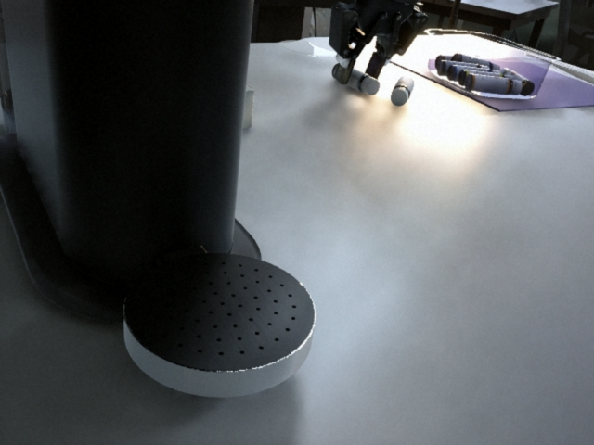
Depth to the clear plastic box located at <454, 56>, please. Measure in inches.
About 32.5 in
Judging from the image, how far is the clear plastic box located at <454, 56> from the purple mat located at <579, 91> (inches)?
About 10.1 in
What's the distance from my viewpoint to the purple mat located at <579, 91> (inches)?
About 36.7 in
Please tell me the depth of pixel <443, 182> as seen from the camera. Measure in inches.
About 21.0 in
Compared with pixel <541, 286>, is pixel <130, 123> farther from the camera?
No
